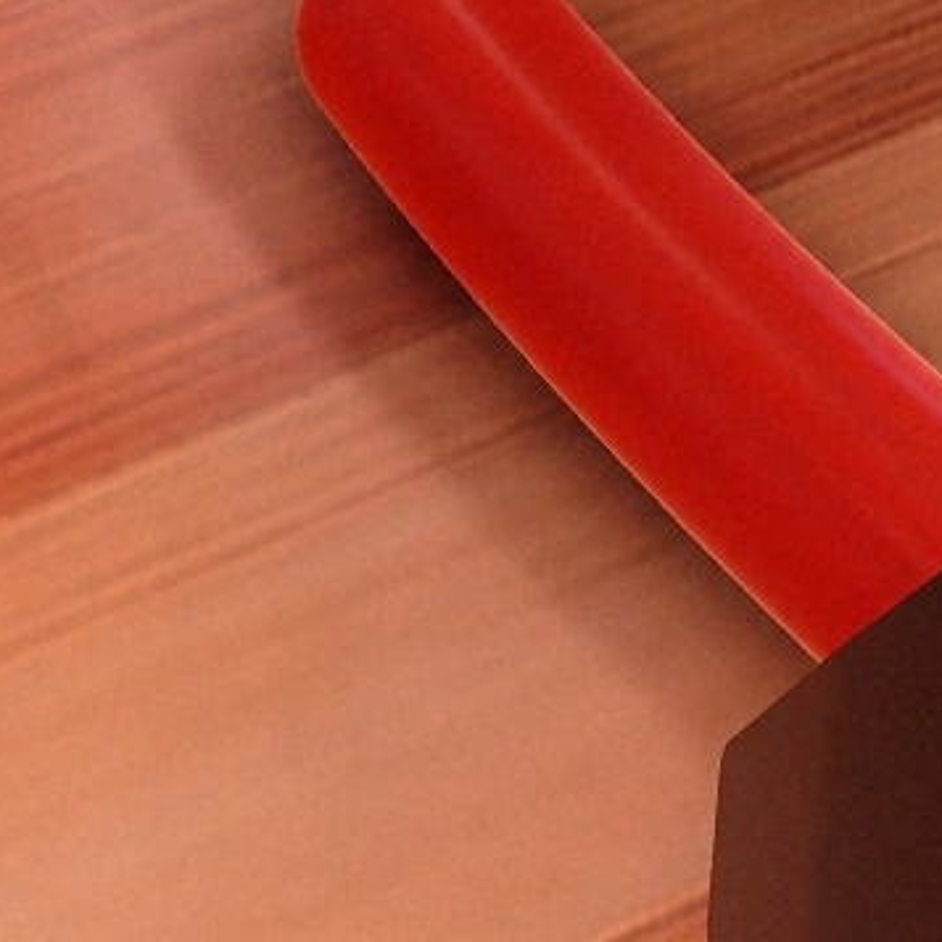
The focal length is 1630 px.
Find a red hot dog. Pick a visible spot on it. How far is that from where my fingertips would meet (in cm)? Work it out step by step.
Where the fingertips would meet: at (307, 837), depth: about 8.2 cm
Red hot dog: at (803, 492), depth: about 13.7 cm
Ahead = object depth - fingertip depth = 13.7 - 8.2 = 5.5 cm
Right of the fingertips: about 4.2 cm
Down from the fingertips: about -1.1 cm
Distance = sqrt(ahead^2 + right^2 + down^2) = sqrt(5.5^2 + 4.2^2 + (-1.1)^2) = 7.0 cm
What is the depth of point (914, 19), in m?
0.18
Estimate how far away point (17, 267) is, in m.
0.17
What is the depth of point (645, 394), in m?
0.14
